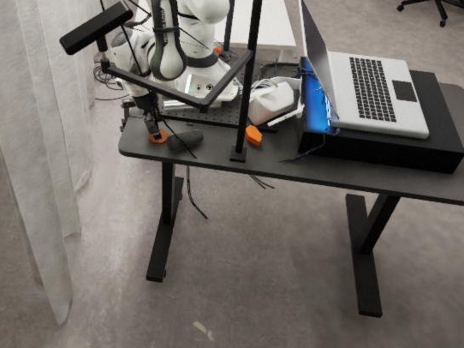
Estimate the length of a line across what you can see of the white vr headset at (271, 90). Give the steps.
Real size ≈ 12.3 cm
Edges: (266, 78), (282, 112)
Apparent size = √((282 − 266)² + (112 − 78)²) = 38 px
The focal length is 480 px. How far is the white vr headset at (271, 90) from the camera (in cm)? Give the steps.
Distance from the camera = focal length × real size / apparent size = 480 × 12.3 / 38 = 155.4 cm
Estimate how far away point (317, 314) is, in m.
2.030
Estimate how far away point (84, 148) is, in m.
2.345
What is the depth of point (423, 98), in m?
1.600
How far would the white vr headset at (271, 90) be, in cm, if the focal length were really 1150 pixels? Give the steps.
Distance from the camera = focal length × real size / apparent size = 1150 × 12.3 / 38 = 372.2 cm
